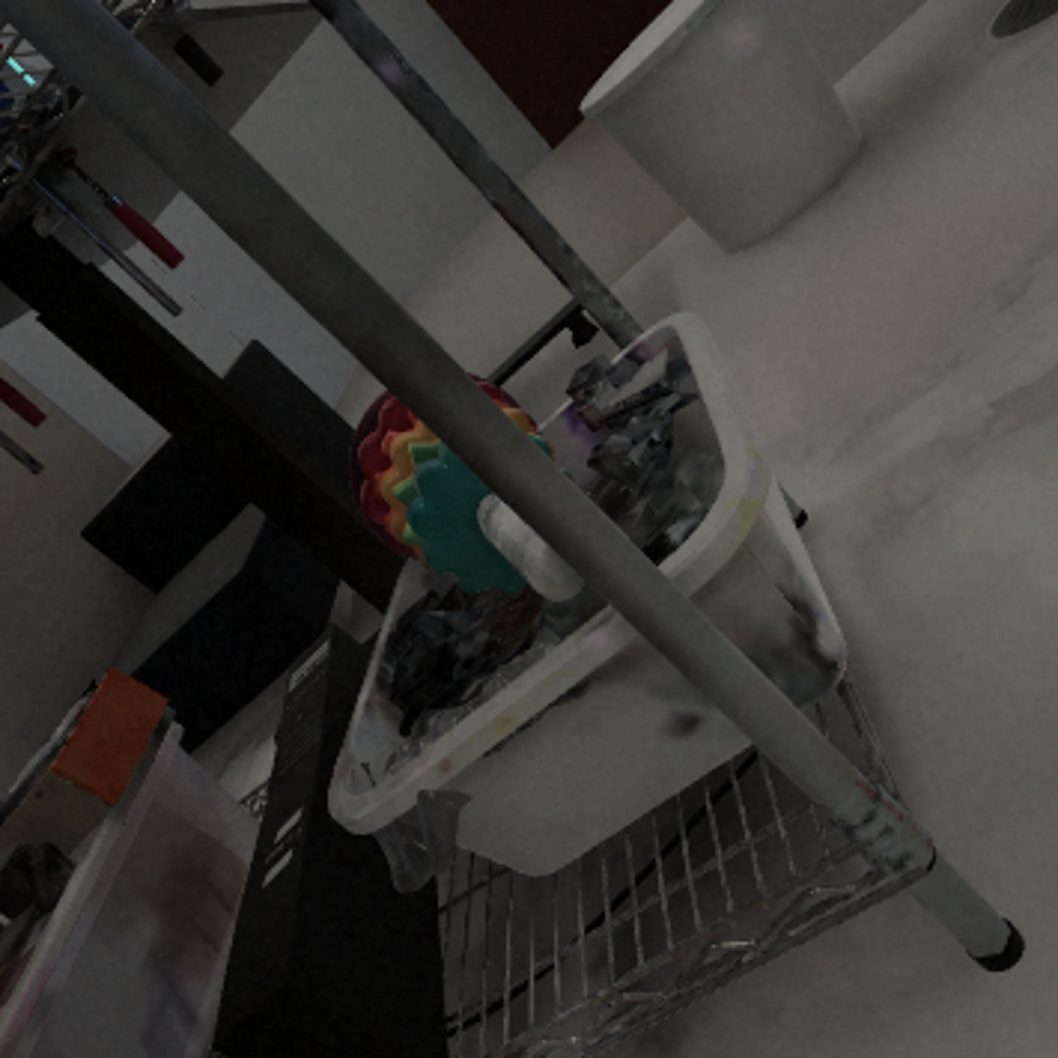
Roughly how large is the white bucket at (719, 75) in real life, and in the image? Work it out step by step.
Real span ≈ 36.8 cm
Edges: (658, 16), (828, 186)
Apparent span = sqrt((828 - 658)^2 + (186 - 16)^2) = 240 px
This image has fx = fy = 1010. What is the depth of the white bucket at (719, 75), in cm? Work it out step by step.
Depth = focal length * real span / apparent span = 1010 * 36.8 / 240 = 154.9 cm
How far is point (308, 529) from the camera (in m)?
1.295
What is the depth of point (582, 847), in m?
0.619
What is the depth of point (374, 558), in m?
1.313
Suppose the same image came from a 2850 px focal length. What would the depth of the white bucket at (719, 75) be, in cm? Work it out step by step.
Depth = focal length * real span / apparent span = 2850 * 36.8 / 240 = 437.0 cm
